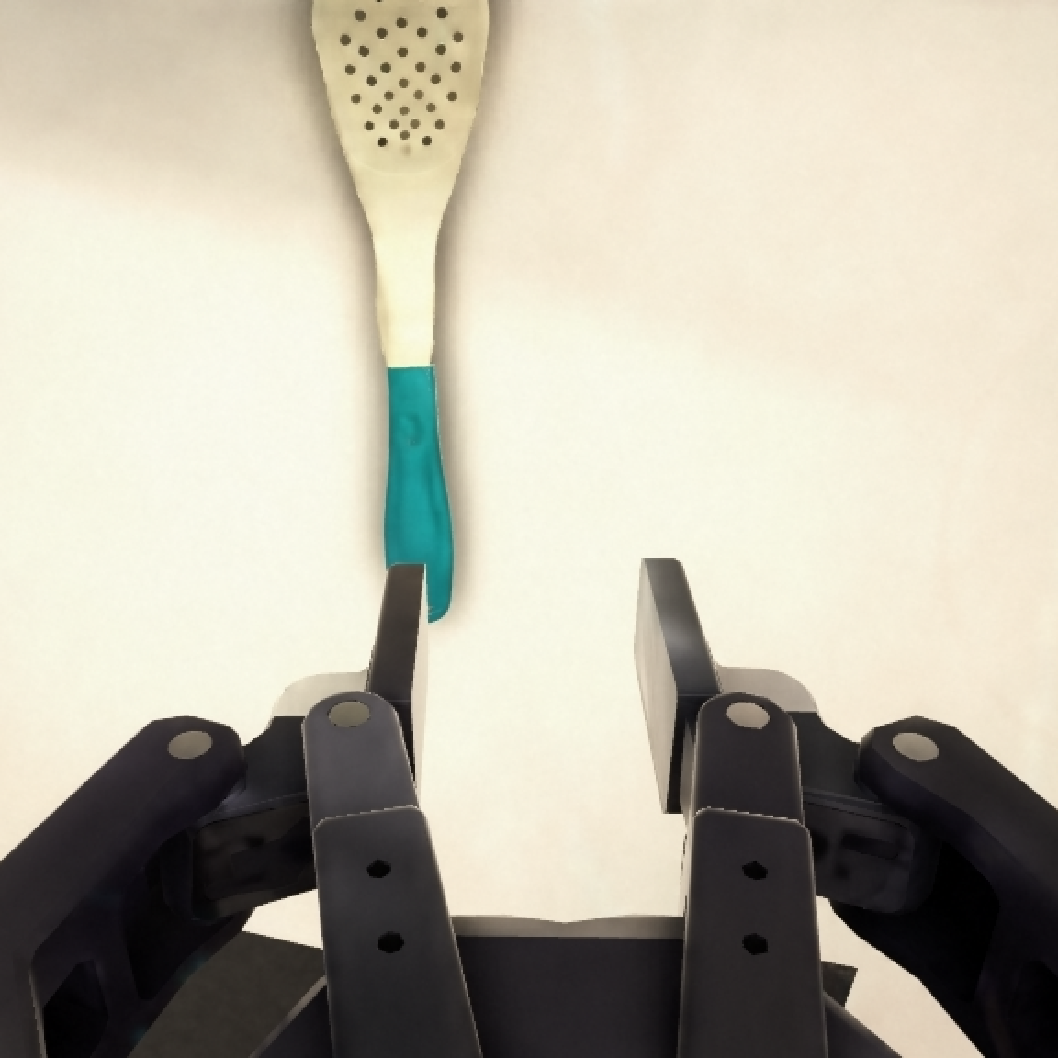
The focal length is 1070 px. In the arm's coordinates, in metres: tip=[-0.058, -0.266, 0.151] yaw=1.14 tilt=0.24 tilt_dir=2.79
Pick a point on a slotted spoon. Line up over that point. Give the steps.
Slotted spoon: at (410, 180)
Where the gripper would land: (522, 481)
Offset right in the picture ≈ -0.028 m
Offset up in the picture ≈ 0.074 m
Picture right, in the arm's axes = (cos(yaw), sin(yaw)) = (cos(1.14), sin(1.14)) = (0.418, 0.909)
Picture up, in the arm's axes = (-sin(yaw), cos(yaw)) = (-0.909, 0.418)
Move = offset right · picture right + offset up · picture up = -0.028 · (0.418, 0.909) + 0.074 · (-0.909, 0.418) = (-0.079, 0.005) m
Goal = tip + move = (-0.058, -0.266) + (-0.079, 0.005) = (-0.137, -0.261) m
Distance to move = √((-0.079)² + 0.005²) = 0.079 m
Already lined up (within 0.02 m)? 0.079 ≥ 0.02, so no
